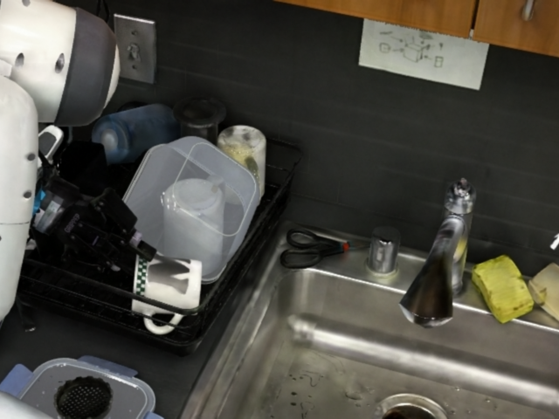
the black dish rack at pixel (x=62, y=273) depth from viewpoint: 1.4m
depth of the faucet spout at pixel (x=434, y=283): 1.3m
closer to camera (the black scissors at pixel (x=307, y=247) vs the sink strainer at pixel (x=106, y=401)): the sink strainer
